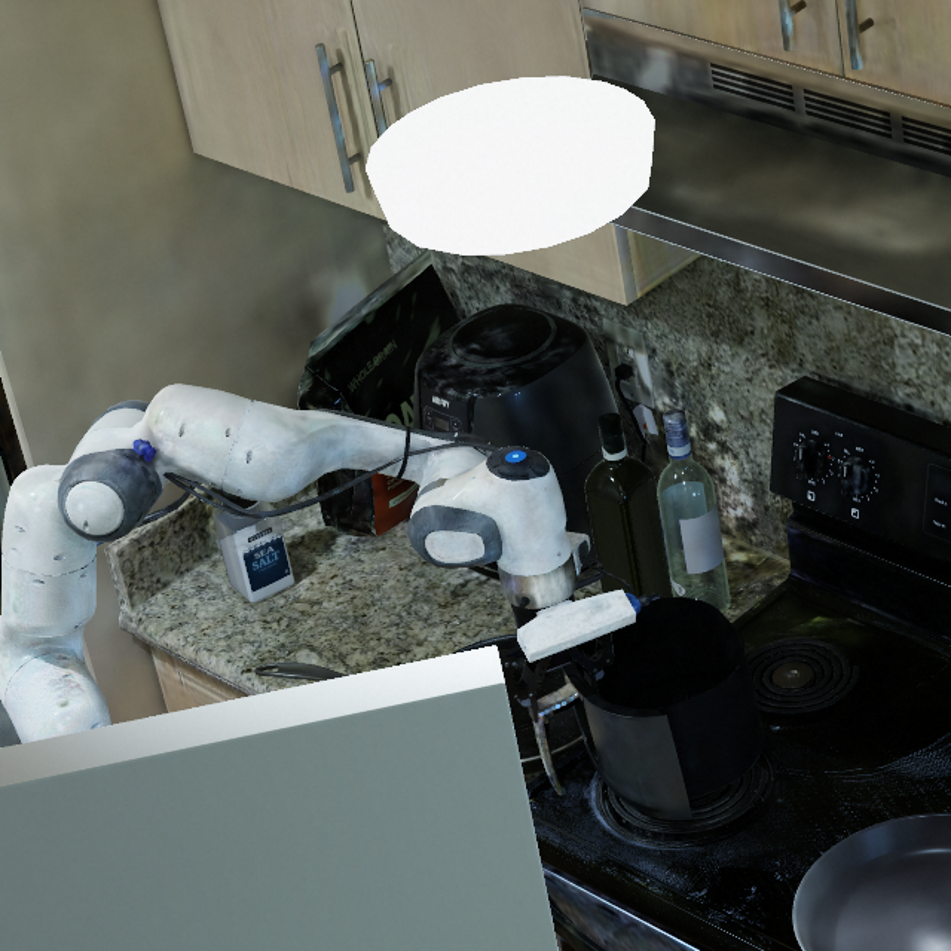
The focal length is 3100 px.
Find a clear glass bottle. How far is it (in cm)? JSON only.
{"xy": [675, 488], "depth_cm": 403.4}
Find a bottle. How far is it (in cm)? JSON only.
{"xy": [254, 560], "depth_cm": 431.2}
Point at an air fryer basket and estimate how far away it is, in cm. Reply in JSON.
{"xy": [699, 636], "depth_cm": 378.3}
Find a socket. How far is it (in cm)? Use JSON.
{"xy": [633, 352], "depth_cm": 423.4}
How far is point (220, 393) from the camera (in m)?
3.53
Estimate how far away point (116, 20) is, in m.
4.07
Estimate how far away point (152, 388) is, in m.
4.31
